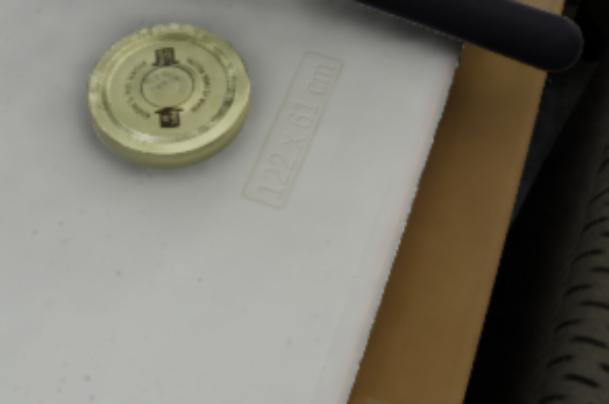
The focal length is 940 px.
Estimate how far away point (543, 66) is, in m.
0.390
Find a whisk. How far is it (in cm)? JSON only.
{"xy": [467, 15], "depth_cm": 38.8}
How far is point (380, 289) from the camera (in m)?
0.342
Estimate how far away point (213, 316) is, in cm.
33.4
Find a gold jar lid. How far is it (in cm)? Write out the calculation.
Location: (195, 108)
Edge pixels: (86, 96), (249, 96)
Apparent size = 249 - 86 = 163 px
Real size ≈ 6.5 cm
Depth = focal length * real size / apparent size = 940 * 6.5 / 163 = 37.5 cm
